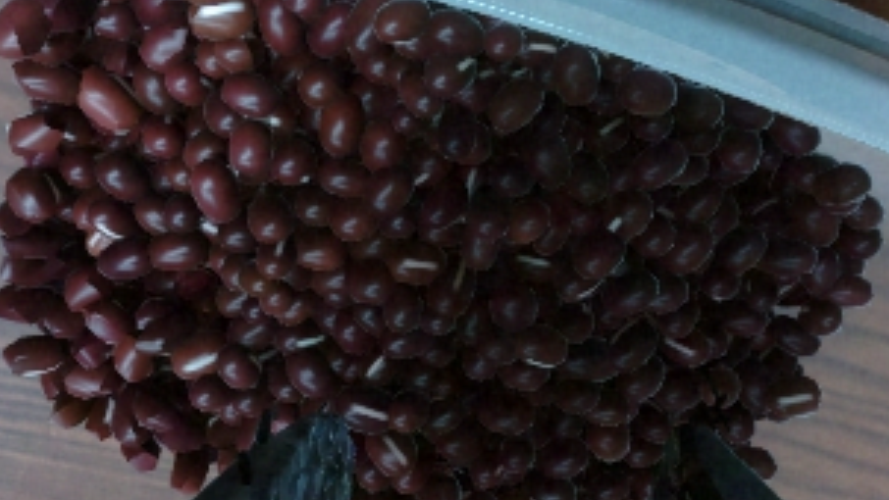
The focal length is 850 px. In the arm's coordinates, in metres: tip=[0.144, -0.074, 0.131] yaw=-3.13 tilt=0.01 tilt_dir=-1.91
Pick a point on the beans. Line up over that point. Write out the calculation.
Beans: pixel (98, 42)
Going straight down, the gripper lands at: (508, 303)
Error right in the picture ≈ -0.057 m
Error up in the picture ≈ 0.039 m
Picture right, in the arm's axes = (cos(yaw), sin(yaw)) = (cos(-3.13), sin(-3.13)) = (-1.000, -0.012)
Picture up, in the arm's axes = (-sin(yaw), cos(yaw)) = (0.012, -1.000)
Move = error right · picture right + error up · picture up = -0.057 · (-1.000, -0.012) + 0.039 · (0.012, -1.000) = (0.057, -0.038) m
New position = tip + move = (0.144, -0.074) + (0.057, -0.038) = (0.201, -0.112) m
Length of the move = √(0.057² + (-0.038)²) = 0.069 m
Already lined up (within 0.02 m)? 0.069 ≥ 0.02, so no
